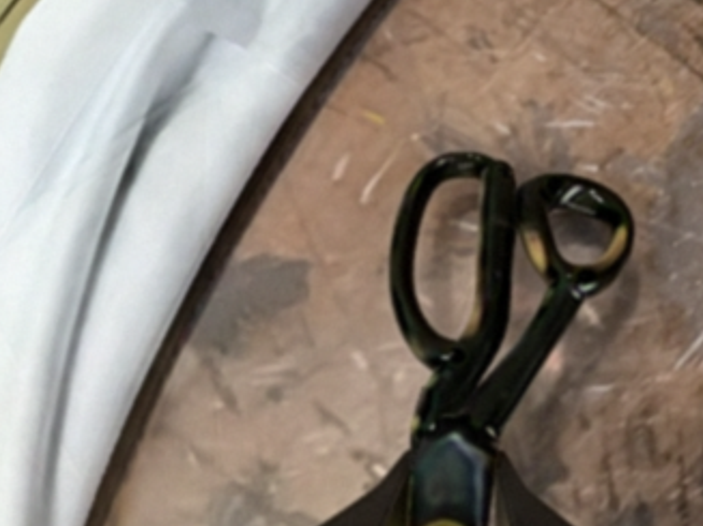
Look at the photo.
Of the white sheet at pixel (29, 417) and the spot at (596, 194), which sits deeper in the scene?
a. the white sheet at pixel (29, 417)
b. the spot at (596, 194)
a.
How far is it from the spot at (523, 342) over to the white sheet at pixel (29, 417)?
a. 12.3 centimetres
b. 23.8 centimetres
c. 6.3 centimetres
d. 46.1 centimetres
b.
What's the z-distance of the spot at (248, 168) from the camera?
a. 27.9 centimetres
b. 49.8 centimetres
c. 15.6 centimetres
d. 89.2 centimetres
a.
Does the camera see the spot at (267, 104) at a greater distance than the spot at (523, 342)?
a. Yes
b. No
a.
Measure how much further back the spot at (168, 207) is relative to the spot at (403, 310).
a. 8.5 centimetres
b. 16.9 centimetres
a.
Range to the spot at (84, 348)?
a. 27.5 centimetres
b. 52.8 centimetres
a.
